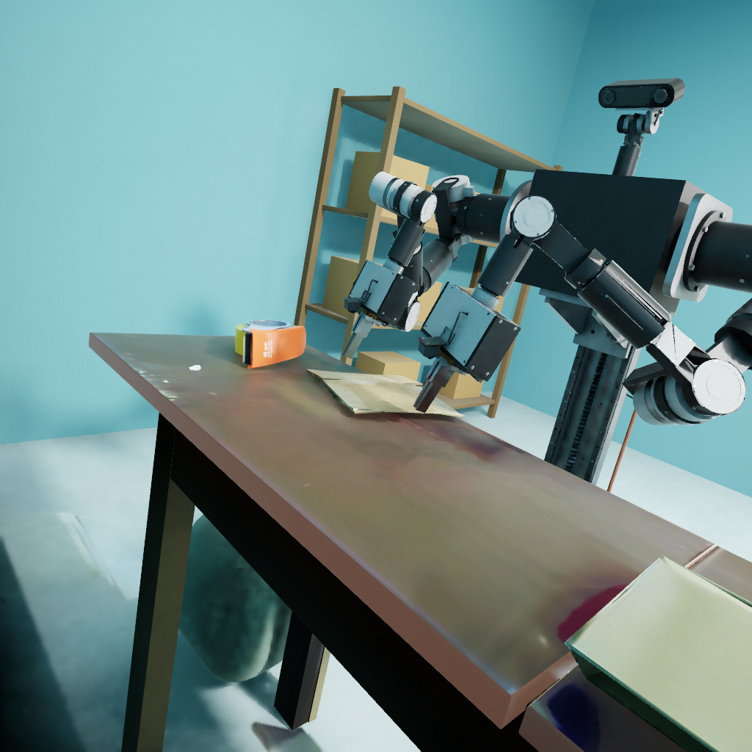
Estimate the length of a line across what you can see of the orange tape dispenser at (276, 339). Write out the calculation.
Real span ≈ 12.9 cm
Endpoints: (235, 347), (306, 334)
Span in the image = √((306 - 235)² + (347 - 334)²) = 72 px
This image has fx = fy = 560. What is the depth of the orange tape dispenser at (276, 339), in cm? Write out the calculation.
Depth = focal length · real span / span in the image = 560 · 12.9 / 72 = 100.3 cm
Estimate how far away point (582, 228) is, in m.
1.179
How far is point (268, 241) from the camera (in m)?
2.564
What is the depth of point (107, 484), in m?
1.941
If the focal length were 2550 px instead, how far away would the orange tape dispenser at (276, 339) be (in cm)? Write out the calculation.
Depth = focal length · real span / span in the image = 2550 · 12.9 / 72 = 456.9 cm
